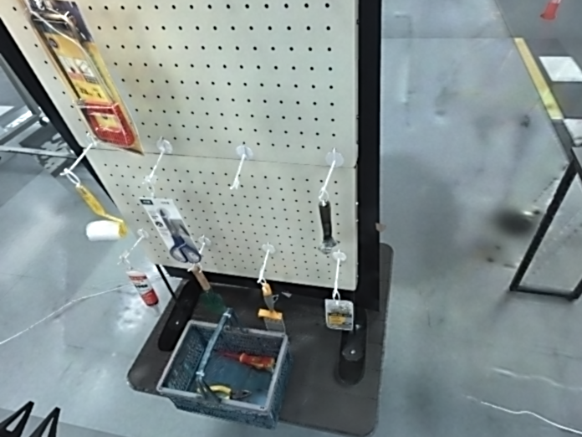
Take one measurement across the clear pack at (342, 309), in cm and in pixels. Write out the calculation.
Real size: about 6.4 cm
Edge pixels: (326, 309), (352, 309)
Size in the image = 352 - 326 = 26 px
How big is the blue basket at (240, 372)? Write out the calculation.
Real size: about 32.6 cm
Edge pixels: (173, 350), (287, 380)
Size in the image = sqrt((287 - 173)^2 + (380 - 350)^2) = 118 px
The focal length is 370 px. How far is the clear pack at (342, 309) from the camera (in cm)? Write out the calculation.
Depth = focal length * real size / size in the image = 370 * 6.4 / 26 = 91.1 cm
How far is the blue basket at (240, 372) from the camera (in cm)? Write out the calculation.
Depth = focal length * real size / size in the image = 370 * 32.6 / 118 = 102.2 cm
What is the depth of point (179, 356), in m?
1.010
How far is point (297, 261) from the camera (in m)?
0.924
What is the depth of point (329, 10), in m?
0.503
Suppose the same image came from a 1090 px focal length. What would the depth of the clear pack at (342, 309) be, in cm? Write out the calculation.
Depth = focal length * real size / size in the image = 1090 * 6.4 / 26 = 268.3 cm
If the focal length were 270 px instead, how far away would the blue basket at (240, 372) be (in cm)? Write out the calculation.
Depth = focal length * real size / size in the image = 270 * 32.6 / 118 = 74.6 cm
